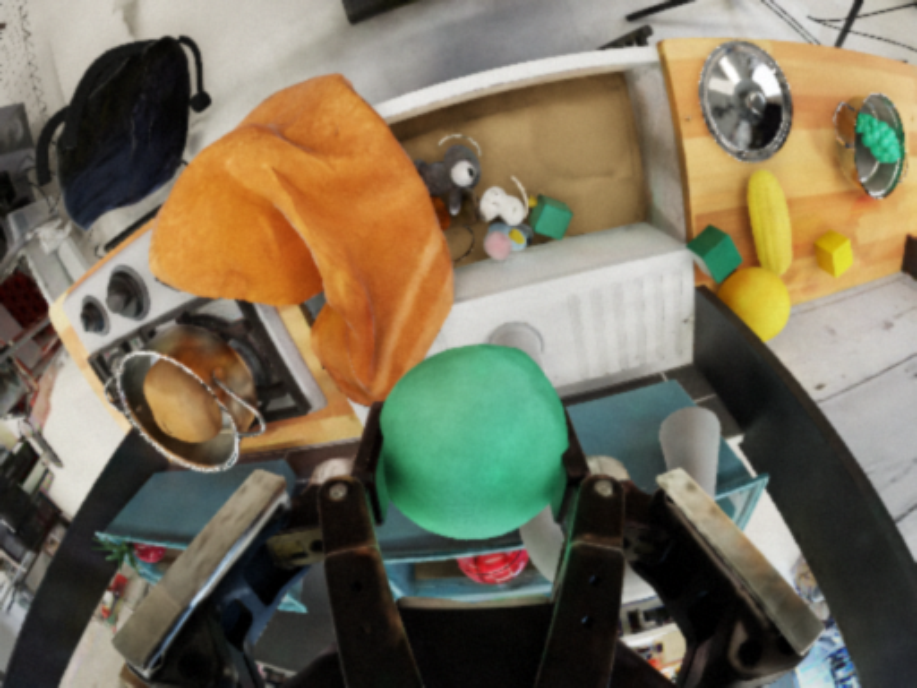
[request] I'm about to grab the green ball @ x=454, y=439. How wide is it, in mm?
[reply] 51 mm, roughly.
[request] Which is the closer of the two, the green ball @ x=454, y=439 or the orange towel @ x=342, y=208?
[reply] The green ball, I think.
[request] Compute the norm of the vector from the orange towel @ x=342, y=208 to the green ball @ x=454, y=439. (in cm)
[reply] roughly 21.9 cm
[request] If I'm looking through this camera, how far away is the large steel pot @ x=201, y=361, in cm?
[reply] It's 25.0 cm away.
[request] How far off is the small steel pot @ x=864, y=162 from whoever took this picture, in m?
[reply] 0.204 m or so.
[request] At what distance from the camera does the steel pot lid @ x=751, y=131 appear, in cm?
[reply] 21.3 cm.
